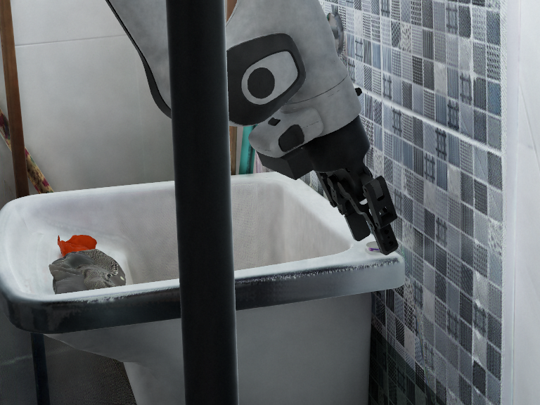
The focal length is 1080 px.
**Need depth of the long wooden pole at pixel (10, 44) from the camera.
1. 1.75 meters
2. 3.37 meters
3. 6.47 meters
4. 12.45 meters**
1. 1.75 meters

**Which has the lower depth value, point (294, 344) or point (129, 276)?
1. point (129, 276)
2. point (294, 344)**
2. point (294, 344)

**What's the range from the camera to point (360, 223)?
1. 0.64 meters
2. 1.32 meters
3. 2.74 meters
4. 0.31 meters**
2. 1.32 meters

**What is the true 3D distance from point (360, 223) to the long wooden pole at pixel (10, 44)?
1. 0.36 meters
2. 0.52 meters
3. 1.06 meters
4. 0.74 meters**
4. 0.74 meters

**Distance, point (247, 48) to point (294, 344)?
1. 0.21 meters
2. 0.69 meters
3. 0.38 meters**
3. 0.38 meters

**For point (186, 18) and point (171, 324), which is farther from the camera?
1. point (186, 18)
2. point (171, 324)**
2. point (171, 324)

